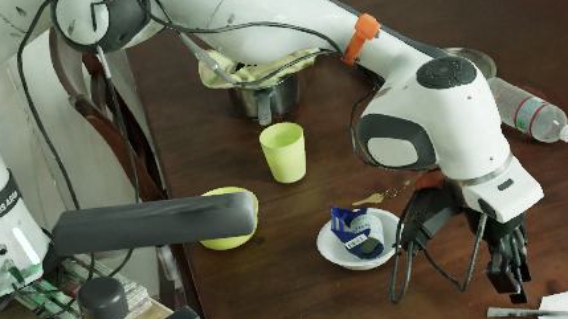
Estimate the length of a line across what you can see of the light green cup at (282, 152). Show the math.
Actual size: about 10.4 cm
Edge pixels: (280, 123), (284, 182)
Size in pixels = sqrt((284 - 280)^2 + (182 - 123)^2) = 59 px
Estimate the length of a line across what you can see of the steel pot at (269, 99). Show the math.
Actual size: about 13.3 cm
Edge pixels: (233, 109), (300, 93)
Size in pixels = sqrt((300 - 233)^2 + (109 - 93)^2) = 69 px
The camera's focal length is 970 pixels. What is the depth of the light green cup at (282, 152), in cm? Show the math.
Depth = focal length * actual size / size in pixels = 970 * 10.4 / 59 = 171.0 cm
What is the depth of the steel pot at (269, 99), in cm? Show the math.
Depth = focal length * actual size / size in pixels = 970 * 13.3 / 69 = 187.0 cm
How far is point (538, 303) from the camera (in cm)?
138.6
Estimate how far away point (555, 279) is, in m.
1.42
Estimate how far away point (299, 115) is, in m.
1.85
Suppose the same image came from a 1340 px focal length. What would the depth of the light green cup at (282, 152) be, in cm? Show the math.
Depth = focal length * actual size / size in pixels = 1340 * 10.4 / 59 = 236.2 cm
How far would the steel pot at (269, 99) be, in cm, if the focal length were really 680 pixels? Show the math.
Depth = focal length * actual size / size in pixels = 680 * 13.3 / 69 = 131.1 cm
